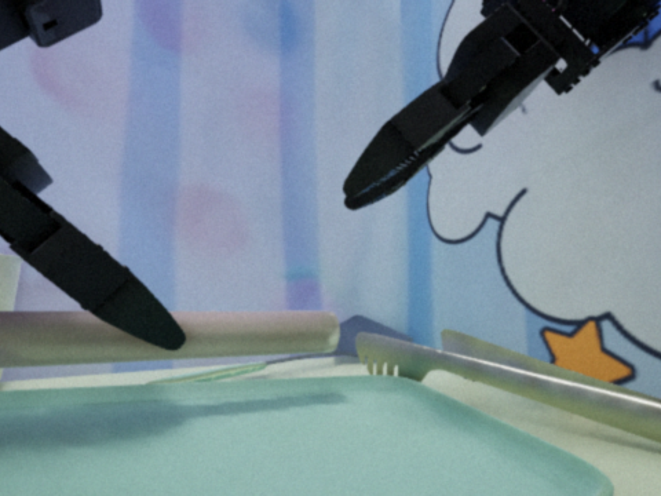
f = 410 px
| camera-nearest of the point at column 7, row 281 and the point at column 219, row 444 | the point at column 219, row 444 |
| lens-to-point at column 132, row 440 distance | 21 cm |
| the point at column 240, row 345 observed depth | 27 cm |
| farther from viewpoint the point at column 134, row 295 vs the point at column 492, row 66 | the point at column 492, row 66 |
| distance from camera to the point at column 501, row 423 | 21 cm |
